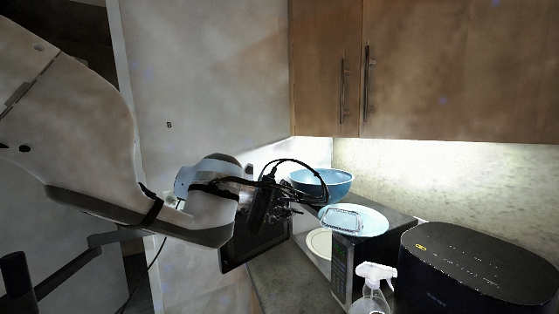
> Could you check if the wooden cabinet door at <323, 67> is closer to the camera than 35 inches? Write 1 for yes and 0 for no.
1
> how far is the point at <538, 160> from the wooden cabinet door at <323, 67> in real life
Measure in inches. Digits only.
25.2
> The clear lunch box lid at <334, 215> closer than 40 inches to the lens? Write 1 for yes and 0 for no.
1
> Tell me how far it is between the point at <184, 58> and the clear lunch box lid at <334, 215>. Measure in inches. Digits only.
34.3
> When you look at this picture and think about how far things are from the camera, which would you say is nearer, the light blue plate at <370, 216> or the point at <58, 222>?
light blue plate at <370, 216>
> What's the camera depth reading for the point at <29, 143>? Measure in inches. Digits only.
5.8
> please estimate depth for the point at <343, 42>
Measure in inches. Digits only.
23.2
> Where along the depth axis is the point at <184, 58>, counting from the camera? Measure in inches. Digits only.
29.0
